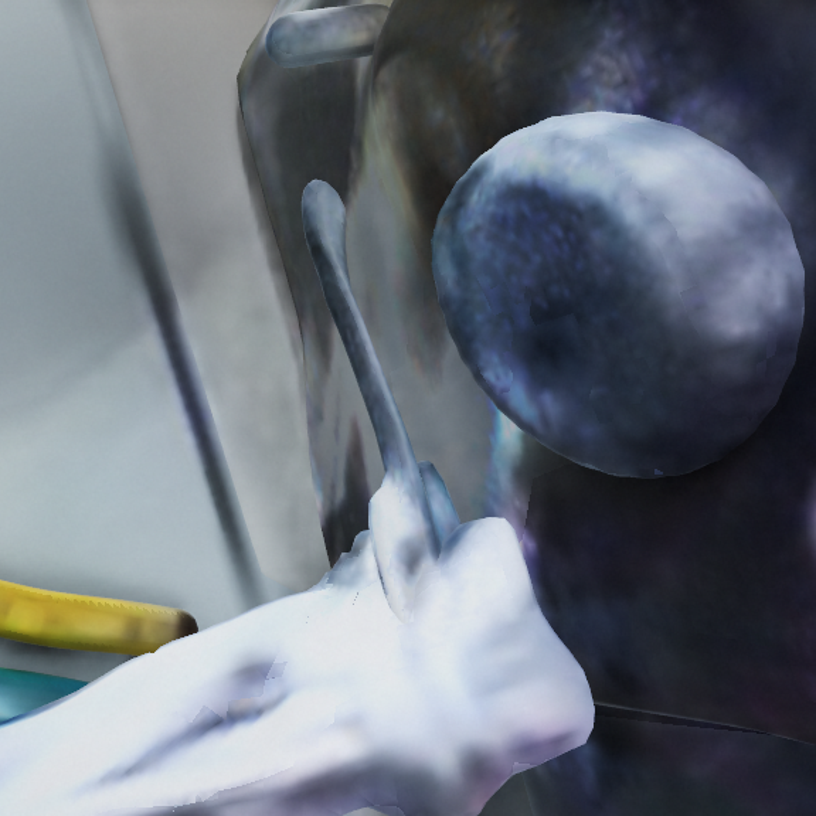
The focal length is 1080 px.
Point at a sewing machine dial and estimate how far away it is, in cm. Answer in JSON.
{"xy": [684, 309], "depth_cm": 13.0}
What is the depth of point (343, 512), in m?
0.25
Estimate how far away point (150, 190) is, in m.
0.26
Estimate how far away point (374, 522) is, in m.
0.18
